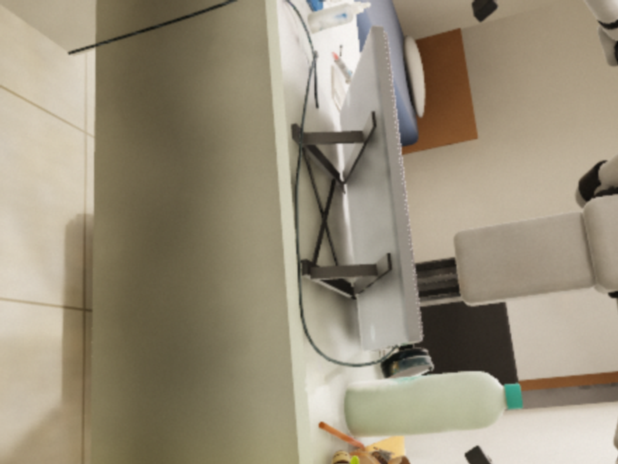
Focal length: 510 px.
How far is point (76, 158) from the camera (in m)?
1.242
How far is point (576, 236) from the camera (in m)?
1.086
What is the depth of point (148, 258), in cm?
65.3
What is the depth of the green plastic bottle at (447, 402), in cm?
60.8
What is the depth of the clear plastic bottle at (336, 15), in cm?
73.7
